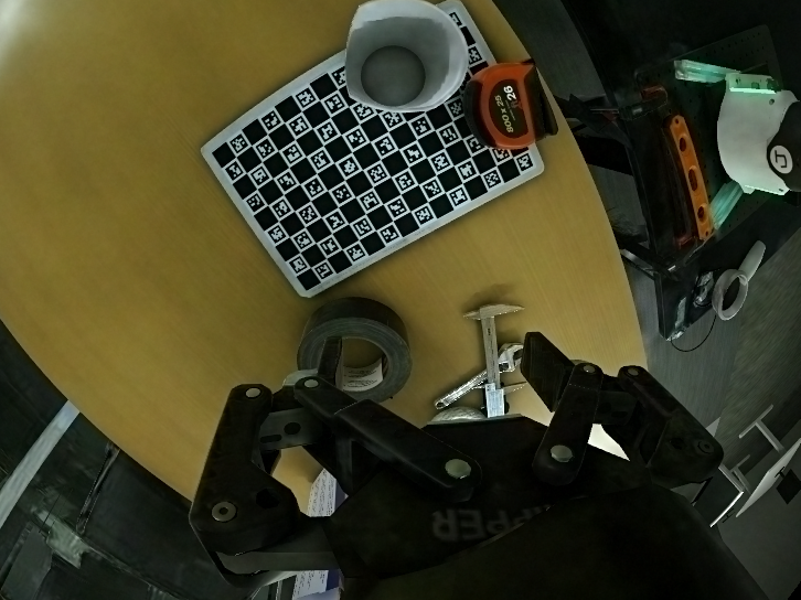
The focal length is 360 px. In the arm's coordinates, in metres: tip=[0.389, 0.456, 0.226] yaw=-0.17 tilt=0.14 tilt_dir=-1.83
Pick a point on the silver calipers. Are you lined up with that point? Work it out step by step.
Silver calipers: pixel (500, 404)
Where the gripper would land: (399, 223)
Offset right in the image ≈ 0.154 m
Offset up in the image ≈ -0.245 m
Image right, in the arm's axes = (cos(yaw), sin(yaw)) = (cos(-0.17), sin(-0.17)) = (0.986, -0.169)
Image up, in the arm's axes = (-sin(yaw), cos(yaw)) = (0.169, 0.986)
Move = offset right · image right + offset up · image up = 0.154 · (0.986, -0.169) + (-0.245) · (0.169, 0.986) = (0.110, -0.268) m
Target = tip + move = (0.389, 0.456) + (0.110, -0.268) = (0.499, 0.188) m
Length of the move = √(0.110² + (-0.268)²) = 0.290 m
Lined up (within 0.02 m)? 0.290 ≥ 0.02, so no
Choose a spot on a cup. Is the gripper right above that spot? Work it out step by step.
Cup: pixel (422, 65)
Where the gripper would land: (399, 223)
Offset right in the image ≈ 0.016 m
Offset up in the image ≈ 0.158 m
Image right, in the arm's axes = (cos(yaw), sin(yaw)) = (cos(-0.17), sin(-0.17)) = (0.986, -0.169)
Image up, in the arm's axes = (-sin(yaw), cos(yaw)) = (0.169, 0.986)
Move = offset right · image right + offset up · image up = 0.016 · (0.986, -0.169) + 0.158 · (0.169, 0.986) = (0.042, 0.153) m
Target = tip + move = (0.389, 0.456) + (0.042, 0.153) = (0.431, 0.609) m
Length of the move = √(0.042² + 0.153²) = 0.159 m
Lined up (within 0.02 m)? 0.159 ≥ 0.02, so no
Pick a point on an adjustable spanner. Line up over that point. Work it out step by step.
Adjustable spanner: pixel (480, 376)
Where the gripper would land: (399, 223)
Offset right in the image ≈ 0.117 m
Offset up in the image ≈ -0.199 m
Image right, in the arm's axes = (cos(yaw), sin(yaw)) = (cos(-0.17), sin(-0.17)) = (0.986, -0.169)
Image up, in the arm's axes = (-sin(yaw), cos(yaw)) = (0.169, 0.986)
Move = offset right · image right + offset up · image up = 0.117 · (0.986, -0.169) + (-0.199) · (0.169, 0.986) = (0.082, -0.216) m
Target = tip + move = (0.389, 0.456) + (0.082, -0.216) = (0.471, 0.240) m
Length of the move = √(0.082² + (-0.216)²) = 0.231 m
Lined up before moving (within 0.02 m)? 0.231 ≥ 0.02, so no
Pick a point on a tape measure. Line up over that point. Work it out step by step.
Tape measure: pixel (502, 99)
Where the gripper would land: (399, 223)
Offset right in the image ≈ 0.080 m
Offset up in the image ≈ 0.128 m
Image right, in the arm's axes = (cos(yaw), sin(yaw)) = (cos(-0.17), sin(-0.17)) = (0.986, -0.169)
Image up, in the arm's axes = (-sin(yaw), cos(yaw)) = (0.169, 0.986)
Move = offset right · image right + offset up · image up = 0.080 · (0.986, -0.169) + 0.128 · (0.169, 0.986) = (0.101, 0.113) m
Target = tip + move = (0.389, 0.456) + (0.101, 0.113) = (0.490, 0.569) m
Length of the move = √(0.101² + 0.113²) = 0.152 m
Lined up before moving (within 0.02 m)? 0.152 ≥ 0.02, so no
